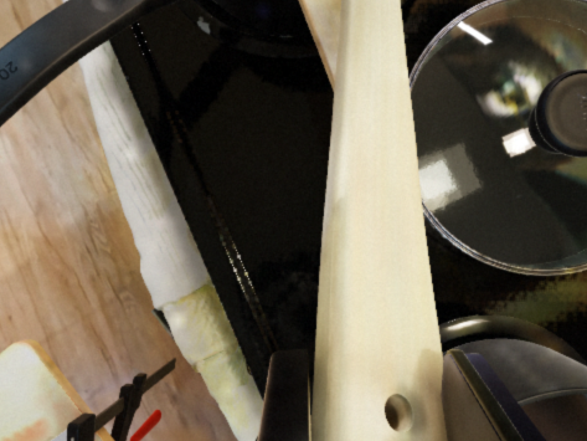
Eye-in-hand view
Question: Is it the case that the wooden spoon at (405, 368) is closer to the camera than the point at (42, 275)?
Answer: yes

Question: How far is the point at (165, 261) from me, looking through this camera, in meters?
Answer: about 0.411 m

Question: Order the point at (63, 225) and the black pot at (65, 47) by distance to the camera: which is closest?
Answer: the black pot at (65, 47)

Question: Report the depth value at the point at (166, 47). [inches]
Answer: about 14.1 in

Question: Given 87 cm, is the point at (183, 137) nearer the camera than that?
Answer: yes

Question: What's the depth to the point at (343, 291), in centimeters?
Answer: about 7.8 cm

